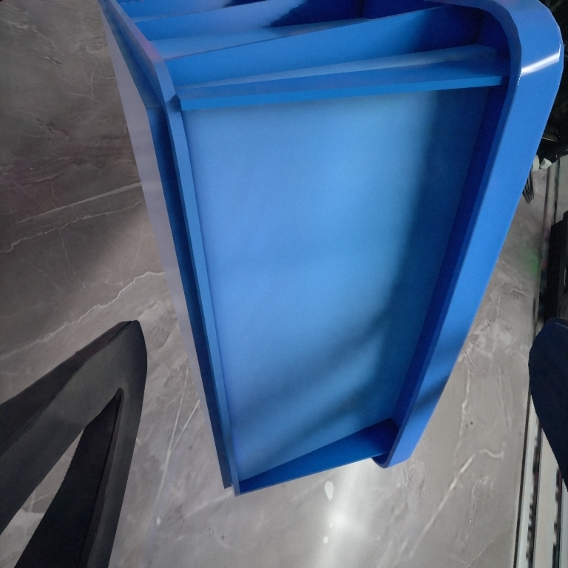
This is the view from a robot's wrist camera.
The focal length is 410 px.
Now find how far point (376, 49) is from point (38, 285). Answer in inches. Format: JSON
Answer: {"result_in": 13.5}
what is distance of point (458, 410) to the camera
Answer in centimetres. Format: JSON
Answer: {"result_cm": 41.6}
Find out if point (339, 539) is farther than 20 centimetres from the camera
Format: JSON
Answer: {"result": true}
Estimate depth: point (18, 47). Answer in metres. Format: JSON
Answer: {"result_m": 0.416}
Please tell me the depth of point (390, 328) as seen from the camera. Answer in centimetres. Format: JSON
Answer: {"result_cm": 10.3}
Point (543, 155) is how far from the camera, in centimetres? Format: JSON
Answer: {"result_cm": 27.1}
